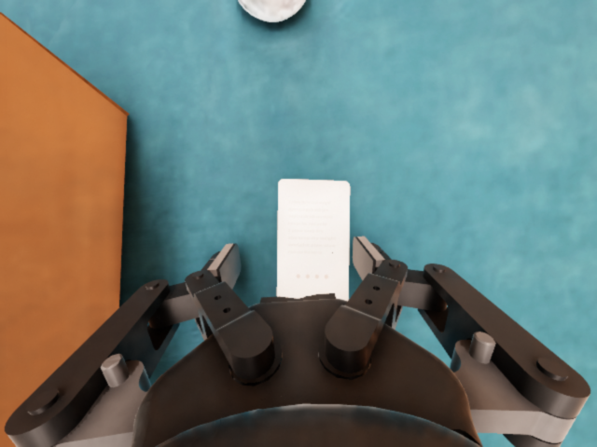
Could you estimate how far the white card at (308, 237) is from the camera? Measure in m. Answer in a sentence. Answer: Its depth is about 0.164 m.
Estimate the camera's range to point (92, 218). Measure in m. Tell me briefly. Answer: Estimated at 0.137 m.
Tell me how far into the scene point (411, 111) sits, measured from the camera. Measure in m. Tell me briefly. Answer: 0.168 m from the camera.
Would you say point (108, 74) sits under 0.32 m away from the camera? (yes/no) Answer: Yes
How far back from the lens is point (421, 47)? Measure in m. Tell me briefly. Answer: Roughly 0.169 m.
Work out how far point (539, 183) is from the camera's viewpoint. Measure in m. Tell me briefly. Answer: Approximately 0.167 m.
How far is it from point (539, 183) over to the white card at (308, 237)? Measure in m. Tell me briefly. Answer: Approximately 0.191 m.
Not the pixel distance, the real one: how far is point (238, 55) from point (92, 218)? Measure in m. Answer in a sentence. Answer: My estimate is 0.162 m.
